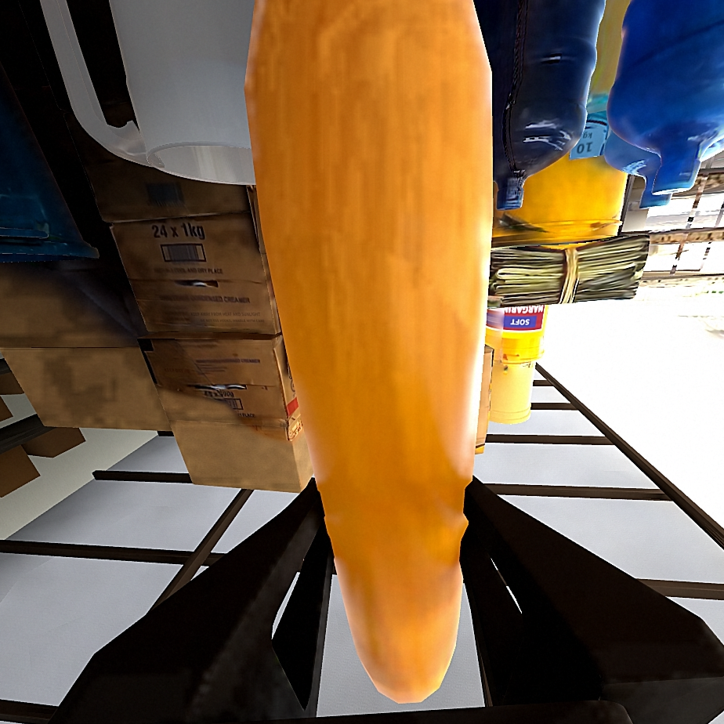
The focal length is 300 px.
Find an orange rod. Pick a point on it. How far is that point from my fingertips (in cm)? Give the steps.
Where the fingertips would meet: at (390, 475), depth ≈ 11.6 cm
Orange rod: at (383, 292), depth ≈ 5.1 cm
Forward = object depth − fingertip depth = 5.1 − 11.6 = -6.5 cm
Right of the fingertips ≈ -0.2 cm
Down from the fingertips ≈ -4.9 cm
Total distance = √(forward² + right² + down²) = √((-6.5)² + (-0.2)² + (-4.9)²) = 8.1 cm
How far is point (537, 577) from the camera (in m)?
0.050
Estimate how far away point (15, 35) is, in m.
0.528
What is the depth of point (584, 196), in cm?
84.9
